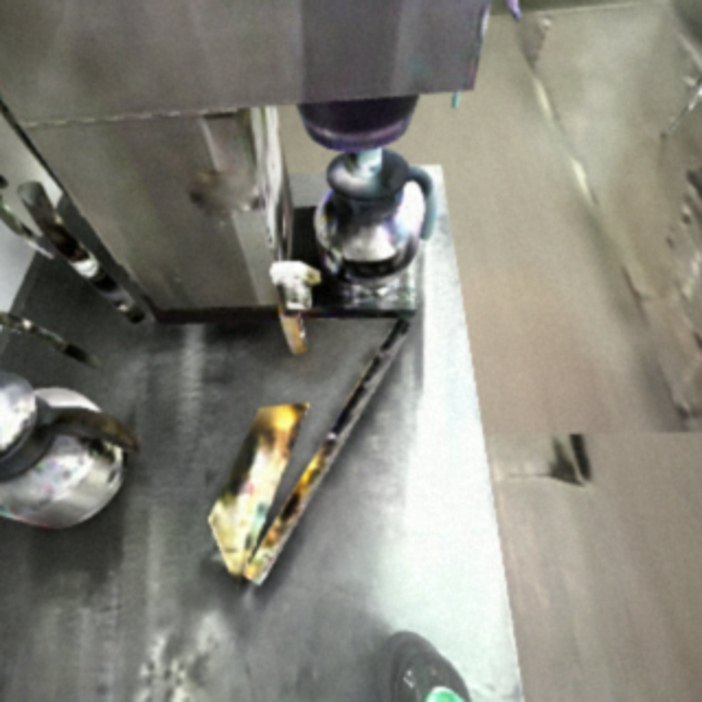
Prompt: Jaw opening for the packet?
Response: about 6.7 cm

Prompt: Distance from camera: which is greater, the packet or the steel coffee carafe at x=34, y=466?
Response: the packet

Prompt: How far off is the long thin strip from whoever took this picture?
Response: about 64.4 cm

Prompt: what length is the packet
Response: about 20.0 cm

